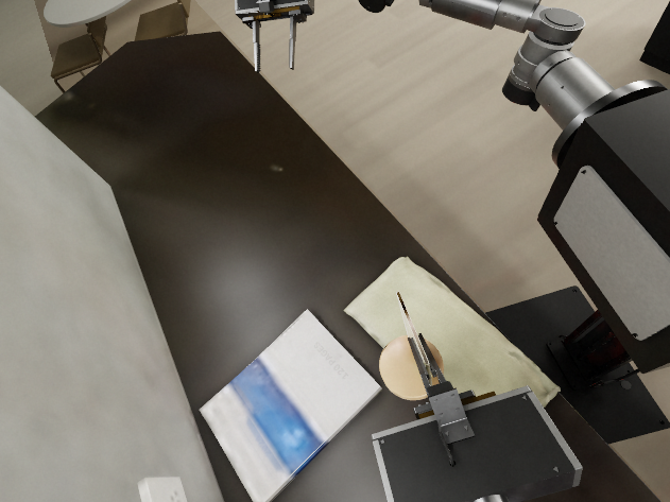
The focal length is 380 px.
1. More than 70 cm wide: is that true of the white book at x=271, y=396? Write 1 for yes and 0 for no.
0
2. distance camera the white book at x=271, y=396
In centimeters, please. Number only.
74.1
